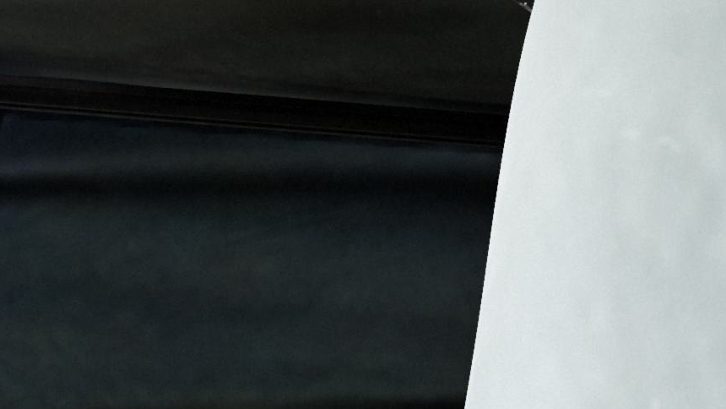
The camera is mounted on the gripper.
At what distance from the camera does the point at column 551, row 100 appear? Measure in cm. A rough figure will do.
12 cm
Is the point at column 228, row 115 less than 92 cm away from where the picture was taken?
yes
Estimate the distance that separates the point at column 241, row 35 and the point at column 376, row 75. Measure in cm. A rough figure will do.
10 cm
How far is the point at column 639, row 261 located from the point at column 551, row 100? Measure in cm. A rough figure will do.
3 cm
